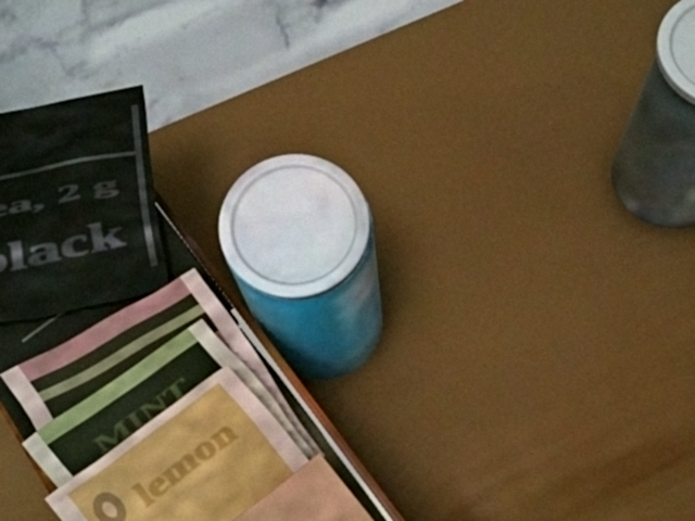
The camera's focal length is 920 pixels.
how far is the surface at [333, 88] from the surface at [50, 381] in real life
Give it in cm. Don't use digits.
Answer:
eighteen centimetres
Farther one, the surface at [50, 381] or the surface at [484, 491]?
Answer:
the surface at [484, 491]
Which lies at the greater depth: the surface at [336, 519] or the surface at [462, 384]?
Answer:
the surface at [462, 384]
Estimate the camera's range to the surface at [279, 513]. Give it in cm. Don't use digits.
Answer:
twenty-five centimetres
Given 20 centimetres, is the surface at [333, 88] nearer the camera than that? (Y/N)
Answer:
N
